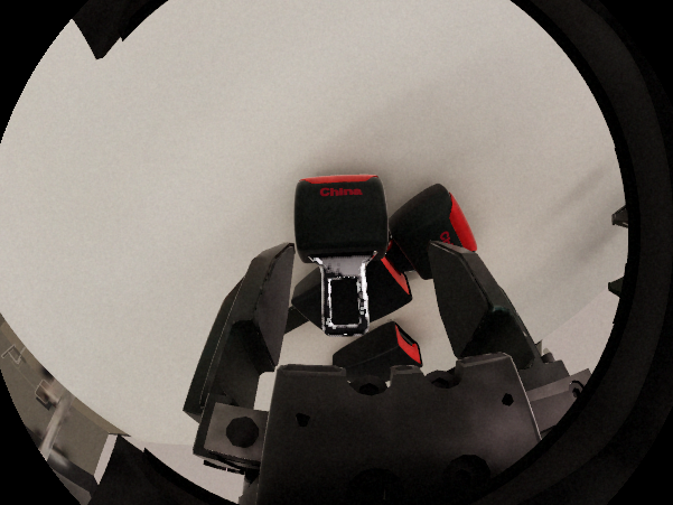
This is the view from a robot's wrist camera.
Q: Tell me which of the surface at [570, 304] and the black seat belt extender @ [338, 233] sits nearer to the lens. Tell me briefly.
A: Closer: the black seat belt extender @ [338, 233]
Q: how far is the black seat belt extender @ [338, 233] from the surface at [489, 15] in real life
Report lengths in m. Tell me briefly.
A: Somewhere around 0.180 metres.
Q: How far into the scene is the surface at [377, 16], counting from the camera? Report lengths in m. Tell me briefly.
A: Roughly 0.097 metres.
